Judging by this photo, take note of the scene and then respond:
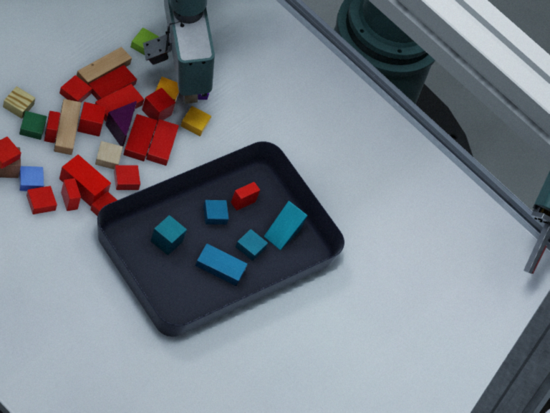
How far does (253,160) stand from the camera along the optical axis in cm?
252.7

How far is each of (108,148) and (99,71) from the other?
122 millimetres

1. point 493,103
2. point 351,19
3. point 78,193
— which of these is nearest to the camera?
point 493,103

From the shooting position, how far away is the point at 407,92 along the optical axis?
2.832m

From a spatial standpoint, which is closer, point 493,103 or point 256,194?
point 493,103

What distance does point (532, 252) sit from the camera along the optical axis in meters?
2.473

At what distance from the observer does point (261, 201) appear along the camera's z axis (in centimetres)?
249.9

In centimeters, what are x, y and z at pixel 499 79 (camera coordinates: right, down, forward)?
(15.3, -8.6, 132.8)

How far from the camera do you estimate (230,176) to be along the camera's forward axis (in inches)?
98.82

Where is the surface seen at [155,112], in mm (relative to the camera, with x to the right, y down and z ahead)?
(-154, -121, 2516)

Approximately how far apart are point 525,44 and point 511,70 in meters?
0.028

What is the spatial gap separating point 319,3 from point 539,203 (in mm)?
1322

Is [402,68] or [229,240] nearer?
[229,240]

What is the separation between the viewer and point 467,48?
1.335m

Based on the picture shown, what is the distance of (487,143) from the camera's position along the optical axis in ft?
11.822

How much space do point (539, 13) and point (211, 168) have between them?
1.499 meters

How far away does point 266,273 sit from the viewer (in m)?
2.440
